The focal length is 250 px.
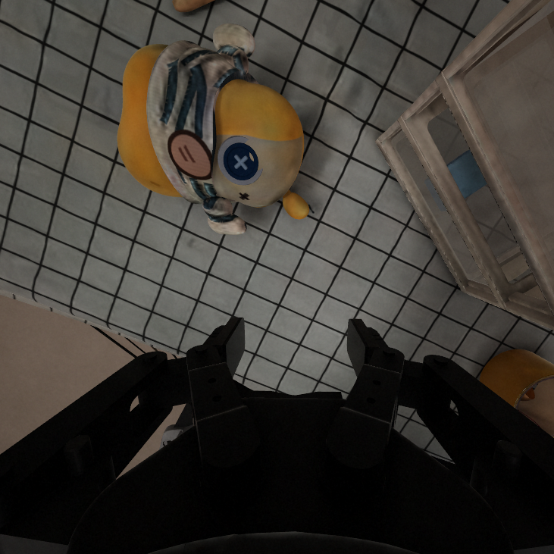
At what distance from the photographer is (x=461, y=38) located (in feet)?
0.797

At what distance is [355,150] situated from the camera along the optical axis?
27.5 cm

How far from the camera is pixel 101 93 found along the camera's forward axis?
288 millimetres

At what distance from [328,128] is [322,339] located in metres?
0.251

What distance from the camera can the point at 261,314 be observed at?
32.7 cm

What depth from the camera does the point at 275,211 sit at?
0.977ft

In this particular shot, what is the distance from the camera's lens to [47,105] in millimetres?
296

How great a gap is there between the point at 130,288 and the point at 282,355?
210 millimetres

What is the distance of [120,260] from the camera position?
328 millimetres

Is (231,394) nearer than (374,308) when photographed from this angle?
Yes

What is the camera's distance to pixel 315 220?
0.970 feet

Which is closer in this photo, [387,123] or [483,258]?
[483,258]

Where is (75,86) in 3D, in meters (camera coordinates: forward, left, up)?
(0.289, 0.209, 0.201)

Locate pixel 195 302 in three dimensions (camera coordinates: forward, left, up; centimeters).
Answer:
(33.2, 10.0, -3.2)

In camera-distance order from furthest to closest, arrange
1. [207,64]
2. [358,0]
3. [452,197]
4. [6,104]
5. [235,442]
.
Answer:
[6,104] > [358,0] > [452,197] > [207,64] > [235,442]

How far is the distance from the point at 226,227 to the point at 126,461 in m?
0.197

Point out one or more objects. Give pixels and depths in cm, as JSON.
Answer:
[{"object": "yellow plush toy", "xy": [205, 101], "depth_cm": 18.8}]

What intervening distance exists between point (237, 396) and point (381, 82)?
0.326 metres
